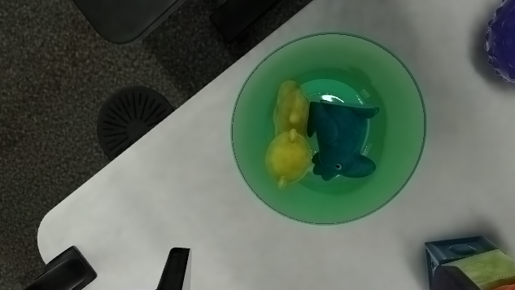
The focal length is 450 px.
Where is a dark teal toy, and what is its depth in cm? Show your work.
Pixel: (336, 137)
Opposite edges: (339, 175), (344, 101)
Apparent span = √((344 - 339)² + (175 - 101)²) = 74 px
True span ≈ 6.4 cm
Distance = focal length · true span / apparent span = 450 · 6.4 / 74 = 38.9 cm
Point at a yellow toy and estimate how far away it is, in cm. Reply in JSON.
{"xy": [286, 148], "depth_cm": 36.5}
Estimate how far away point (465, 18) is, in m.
0.391
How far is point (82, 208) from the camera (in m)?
0.495
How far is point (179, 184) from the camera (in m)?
0.470
